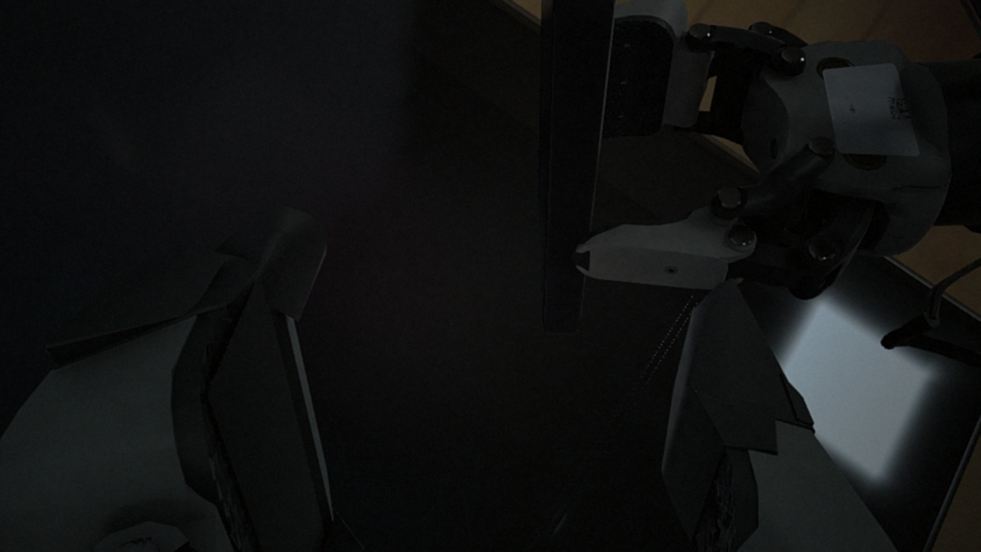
Compute the distance along the gripper's forward axis from the finger tips to the surface at (564,272). (in metres) Answer: 0.117m
Is the target, the surface at (564,272), left or right of where the fingers are? Answer: right
Is the surface at (815,126) less than 0.4m away from the gripper tips or not? Yes or no? Answer: yes
Looking at the gripper, is the surface at (809,129) off to its left or its right? Answer: right
